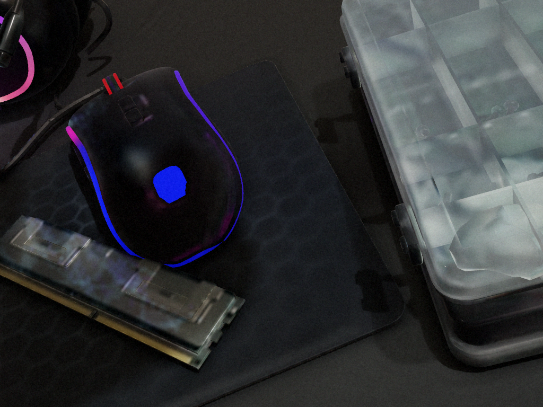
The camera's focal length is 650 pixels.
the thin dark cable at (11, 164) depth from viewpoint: 341 millimeters.
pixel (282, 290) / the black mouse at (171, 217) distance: 53 millimeters.
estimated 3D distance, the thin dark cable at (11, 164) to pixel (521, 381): 266 millimeters.
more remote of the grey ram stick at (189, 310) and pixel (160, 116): Pixel (160, 116).
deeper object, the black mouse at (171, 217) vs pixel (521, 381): The black mouse at (171, 217).
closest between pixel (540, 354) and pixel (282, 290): Pixel (540, 354).
